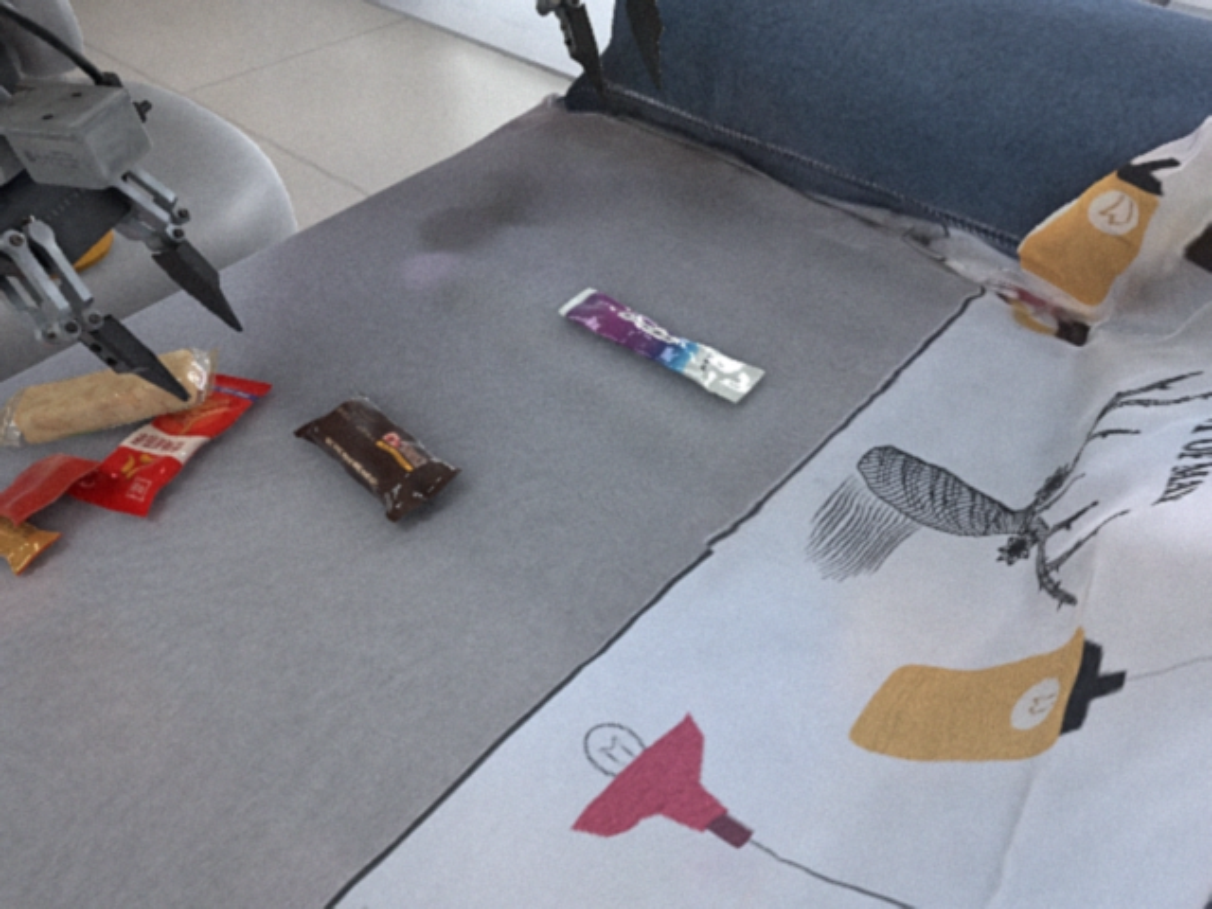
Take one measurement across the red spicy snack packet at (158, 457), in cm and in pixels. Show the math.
Real size: about 12.6 cm
Edge pixels: (100, 506), (252, 380)
Size in the image = sqrt((252 - 100)^2 + (506 - 380)^2) = 197 px
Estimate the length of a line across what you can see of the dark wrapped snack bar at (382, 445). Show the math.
Real size: about 4.5 cm
Edge pixels: (353, 478), (400, 426)
Size in the image = sqrt((400 - 353)^2 + (478 - 426)^2) = 70 px
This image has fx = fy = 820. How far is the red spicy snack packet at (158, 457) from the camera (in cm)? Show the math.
Depth = focal length * real size / size in the image = 820 * 12.6 / 197 = 52.4 cm
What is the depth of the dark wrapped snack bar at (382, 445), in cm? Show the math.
Depth = focal length * real size / size in the image = 820 * 4.5 / 70 = 52.7 cm
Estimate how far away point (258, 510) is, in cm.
50.5
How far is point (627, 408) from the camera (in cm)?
57.7
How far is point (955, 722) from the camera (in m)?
0.36
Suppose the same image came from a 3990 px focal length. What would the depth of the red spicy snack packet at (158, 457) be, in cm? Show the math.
Depth = focal length * real size / size in the image = 3990 * 12.6 / 197 = 255.2 cm
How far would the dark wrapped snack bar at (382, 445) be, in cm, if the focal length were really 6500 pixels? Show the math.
Depth = focal length * real size / size in the image = 6500 * 4.5 / 70 = 417.9 cm
